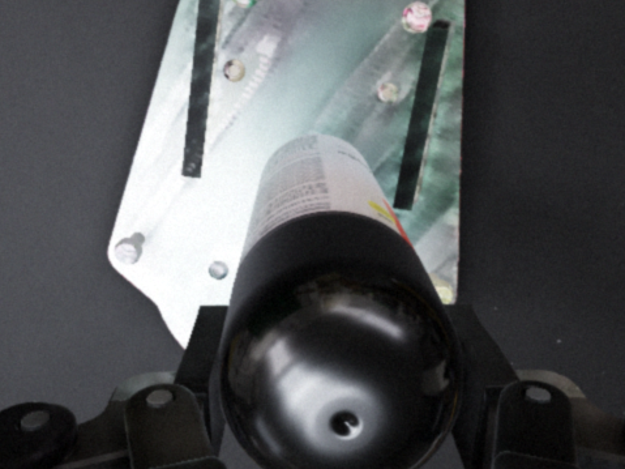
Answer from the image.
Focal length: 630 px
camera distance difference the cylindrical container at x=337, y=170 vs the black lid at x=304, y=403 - 9 centimeters.
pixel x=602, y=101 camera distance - 34 centimeters.
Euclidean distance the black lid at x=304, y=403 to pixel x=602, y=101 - 29 centimeters.
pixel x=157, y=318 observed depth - 37 centimeters.
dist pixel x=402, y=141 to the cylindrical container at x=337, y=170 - 12 centimeters.
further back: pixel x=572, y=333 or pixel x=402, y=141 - Pixel x=572, y=333.
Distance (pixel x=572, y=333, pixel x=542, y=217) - 8 centimeters.
